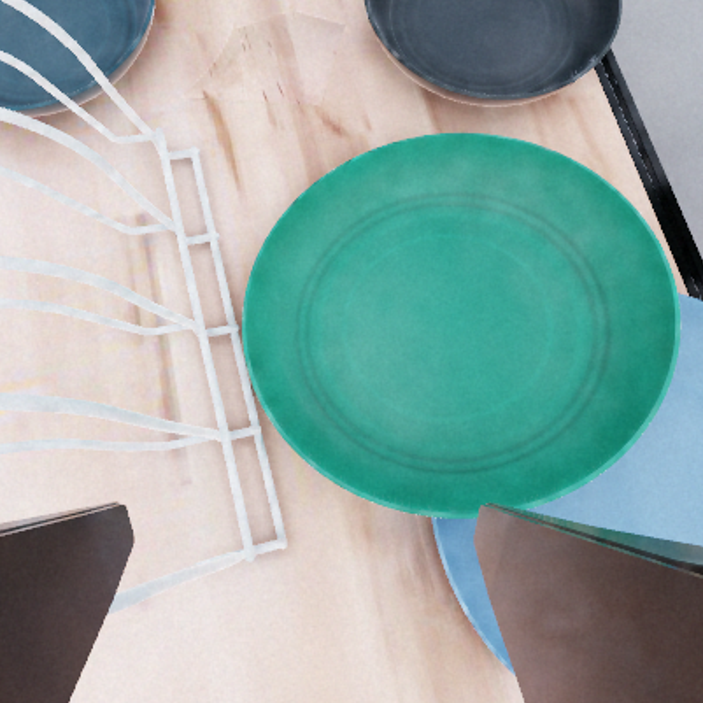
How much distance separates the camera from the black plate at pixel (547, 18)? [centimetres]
Estimated at 43.8 centimetres.
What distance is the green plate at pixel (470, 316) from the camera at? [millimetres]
Looks like 353 millimetres.
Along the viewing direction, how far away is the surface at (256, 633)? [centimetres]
Estimated at 32.6 centimetres.
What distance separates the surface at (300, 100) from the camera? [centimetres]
Looks like 41.5 centimetres.
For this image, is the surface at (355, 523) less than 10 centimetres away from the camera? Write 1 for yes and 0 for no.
0
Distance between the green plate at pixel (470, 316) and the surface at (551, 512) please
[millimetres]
Roughly 132 millimetres.
